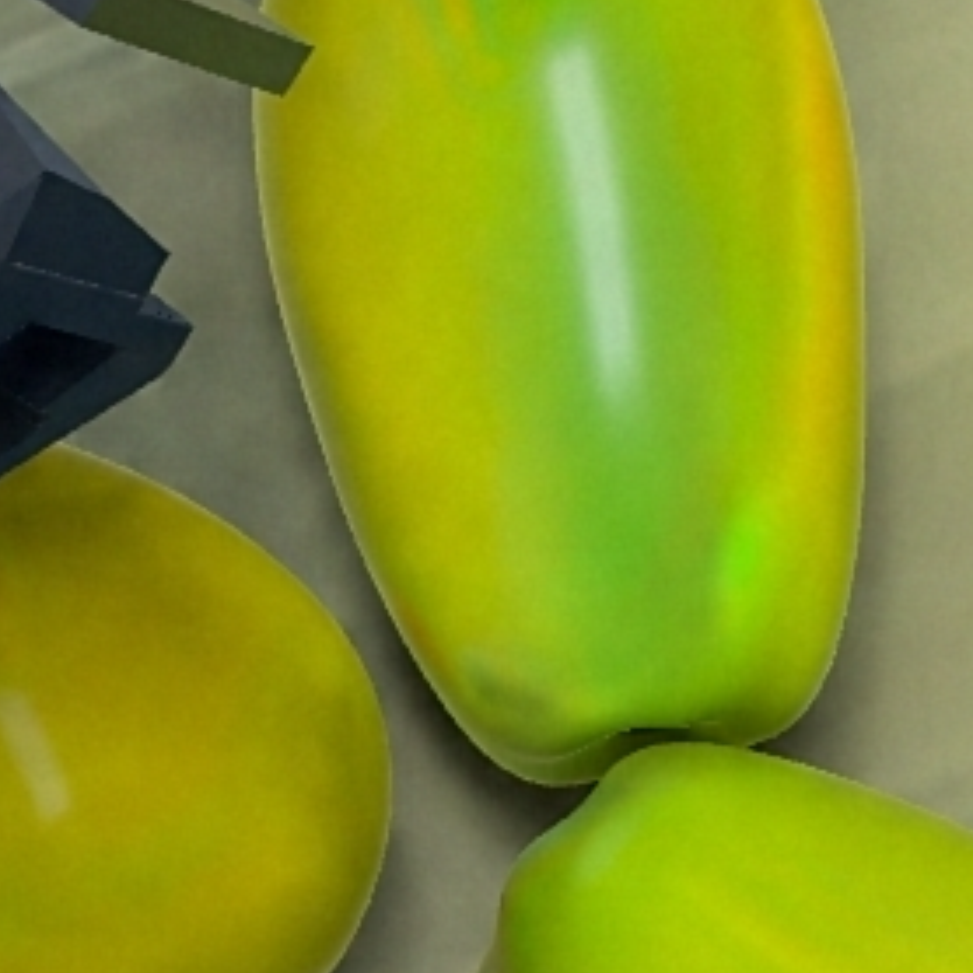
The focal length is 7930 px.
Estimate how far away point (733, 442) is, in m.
0.84
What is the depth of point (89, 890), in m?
0.82
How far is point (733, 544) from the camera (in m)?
0.84
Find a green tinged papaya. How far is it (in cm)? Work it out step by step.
Position in the image: (547, 355)
Endpoints: (287, 325), (860, 201)
Span in the image = sqrt((860 - 287)**2 + (325 - 201)**2) = 586 px
Actual span ~ 6.4 cm
Distance from the camera = focal length * actual span / span in the image = 7930 * 6.4 / 586 = 86.6 cm
